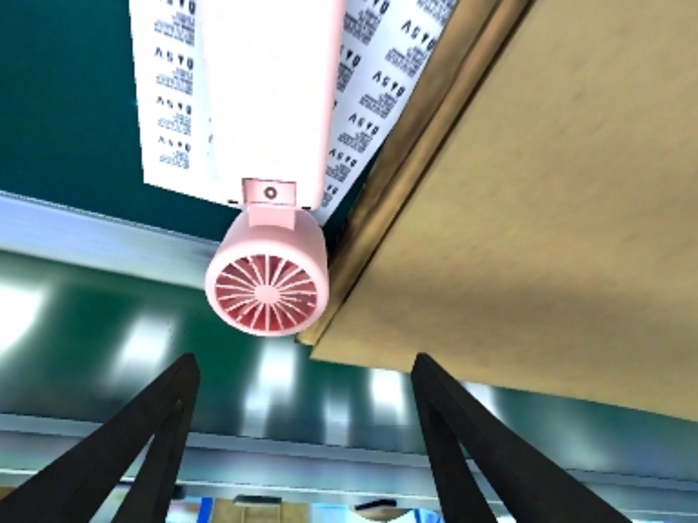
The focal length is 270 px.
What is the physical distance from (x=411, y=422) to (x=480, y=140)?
0.495m

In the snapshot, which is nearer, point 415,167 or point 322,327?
point 415,167

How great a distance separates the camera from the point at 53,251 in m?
0.161

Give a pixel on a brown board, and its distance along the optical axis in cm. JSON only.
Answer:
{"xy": [340, 282], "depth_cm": 18.2}

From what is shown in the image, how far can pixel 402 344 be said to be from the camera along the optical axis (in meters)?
0.234

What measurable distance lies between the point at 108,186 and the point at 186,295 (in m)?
0.110

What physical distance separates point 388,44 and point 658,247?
18.9cm

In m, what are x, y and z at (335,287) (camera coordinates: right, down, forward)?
(-0.012, 0.018, 0.185)

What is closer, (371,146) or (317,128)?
(317,128)

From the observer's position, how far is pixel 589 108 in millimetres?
118

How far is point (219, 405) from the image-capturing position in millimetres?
395

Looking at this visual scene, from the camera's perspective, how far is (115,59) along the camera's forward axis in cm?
10.3

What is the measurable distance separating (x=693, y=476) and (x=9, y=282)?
1.516 metres

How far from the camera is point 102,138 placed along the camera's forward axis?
0.122m

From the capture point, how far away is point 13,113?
0.356 feet

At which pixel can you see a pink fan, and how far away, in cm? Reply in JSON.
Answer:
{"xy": [277, 126], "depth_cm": 9.4}

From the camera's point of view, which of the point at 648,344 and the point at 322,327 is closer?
the point at 322,327

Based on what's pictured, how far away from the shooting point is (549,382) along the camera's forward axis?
1.023ft

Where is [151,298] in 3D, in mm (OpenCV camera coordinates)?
(-178, 34, 217)
